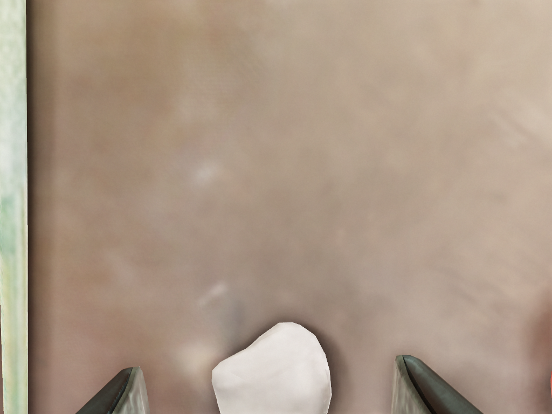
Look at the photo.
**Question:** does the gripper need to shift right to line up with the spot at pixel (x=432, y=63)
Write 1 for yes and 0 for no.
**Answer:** 1

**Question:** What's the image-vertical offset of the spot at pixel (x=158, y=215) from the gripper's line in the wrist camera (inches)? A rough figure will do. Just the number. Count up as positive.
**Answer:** +1

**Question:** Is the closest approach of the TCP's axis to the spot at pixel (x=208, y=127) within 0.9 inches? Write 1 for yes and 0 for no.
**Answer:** 0

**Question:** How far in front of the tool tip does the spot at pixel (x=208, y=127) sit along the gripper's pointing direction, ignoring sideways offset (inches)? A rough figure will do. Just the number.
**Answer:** 1

